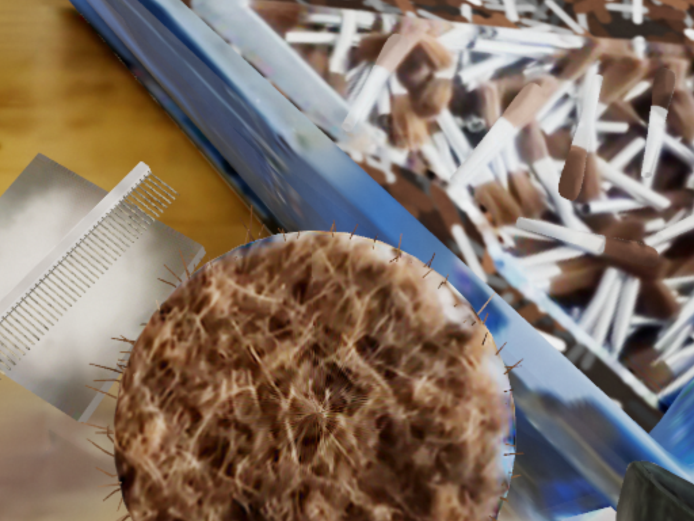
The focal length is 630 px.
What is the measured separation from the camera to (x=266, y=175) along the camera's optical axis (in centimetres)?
28.8

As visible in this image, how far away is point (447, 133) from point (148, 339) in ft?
0.50

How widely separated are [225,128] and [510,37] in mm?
131

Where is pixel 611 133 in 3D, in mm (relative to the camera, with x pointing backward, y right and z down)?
(-269, 110, -52)

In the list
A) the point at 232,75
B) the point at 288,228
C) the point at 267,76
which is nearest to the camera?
the point at 232,75

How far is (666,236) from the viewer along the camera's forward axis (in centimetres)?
24.9

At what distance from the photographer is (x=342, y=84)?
24.3 cm

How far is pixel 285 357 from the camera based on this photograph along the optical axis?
13.4 cm

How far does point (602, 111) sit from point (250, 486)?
0.727 feet

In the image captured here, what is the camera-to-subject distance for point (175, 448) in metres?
0.13

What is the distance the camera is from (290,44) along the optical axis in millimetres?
246

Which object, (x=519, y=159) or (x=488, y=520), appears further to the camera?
(x=519, y=159)

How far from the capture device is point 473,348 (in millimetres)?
137

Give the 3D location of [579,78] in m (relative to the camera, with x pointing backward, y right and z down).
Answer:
(-0.274, 0.098, -0.076)

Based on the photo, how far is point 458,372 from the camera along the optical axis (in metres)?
0.14

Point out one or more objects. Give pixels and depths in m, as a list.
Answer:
- grey metal plate [88, 324]: 0.305 m
- silver metal comb [30, 285]: 0.306 m

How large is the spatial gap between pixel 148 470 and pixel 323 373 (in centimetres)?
4.1

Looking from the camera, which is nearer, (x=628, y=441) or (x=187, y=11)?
(x=628, y=441)
